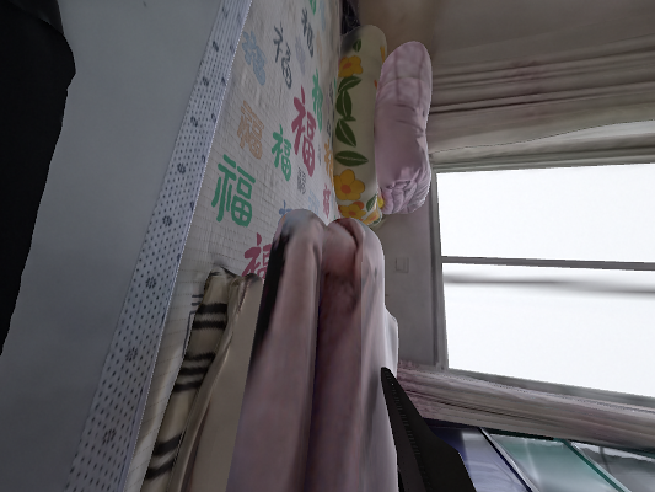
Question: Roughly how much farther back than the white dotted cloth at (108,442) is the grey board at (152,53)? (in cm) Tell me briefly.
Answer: Roughly 3.0 cm farther from the camera.

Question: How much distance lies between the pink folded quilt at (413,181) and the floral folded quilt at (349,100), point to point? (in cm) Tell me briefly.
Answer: 43.8 cm or so.

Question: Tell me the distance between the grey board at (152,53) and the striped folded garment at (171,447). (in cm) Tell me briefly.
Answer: 36.2 cm or so.

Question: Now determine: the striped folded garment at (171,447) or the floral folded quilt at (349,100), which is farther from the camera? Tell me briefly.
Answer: That's the floral folded quilt.

